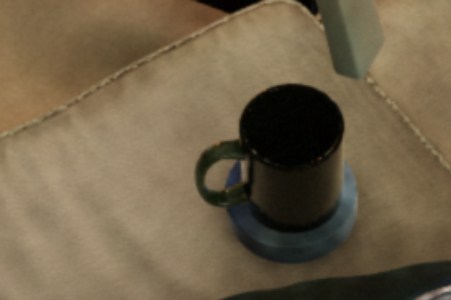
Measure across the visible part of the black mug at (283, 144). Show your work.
True span ≈ 11.9 cm
Edge pixels: (254, 217), (308, 85)
Apparent span = √((308 - 254)² + (217 - 85)²) = 143 px
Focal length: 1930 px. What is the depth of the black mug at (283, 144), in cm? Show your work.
Depth = focal length · true span / apparent span = 1930 · 11.9 / 143 = 160.6 cm
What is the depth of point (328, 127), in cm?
155.6
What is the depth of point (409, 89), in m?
1.732
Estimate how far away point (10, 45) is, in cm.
227.0
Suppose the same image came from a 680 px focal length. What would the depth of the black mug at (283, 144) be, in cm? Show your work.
Depth = focal length · true span / apparent span = 680 · 11.9 / 143 = 56.6 cm
